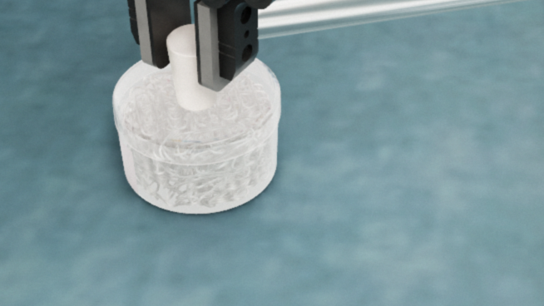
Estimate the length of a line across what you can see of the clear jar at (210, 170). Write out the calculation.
True size ≈ 5.6 cm
Edges: (125, 175), (276, 167)
Size in the image = √((276 - 125)² + (175 - 167)²) = 151 px
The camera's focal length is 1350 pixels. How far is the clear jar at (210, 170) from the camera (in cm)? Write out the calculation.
Distance from the camera = focal length × true size / size in the image = 1350 × 5.6 / 151 = 50.1 cm
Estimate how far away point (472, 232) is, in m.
0.487
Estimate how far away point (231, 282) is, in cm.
47.2
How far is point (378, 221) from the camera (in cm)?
49.3
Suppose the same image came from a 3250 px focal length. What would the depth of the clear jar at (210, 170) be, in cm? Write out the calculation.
Distance from the camera = focal length × true size / size in the image = 3250 × 5.6 / 151 = 120.5 cm
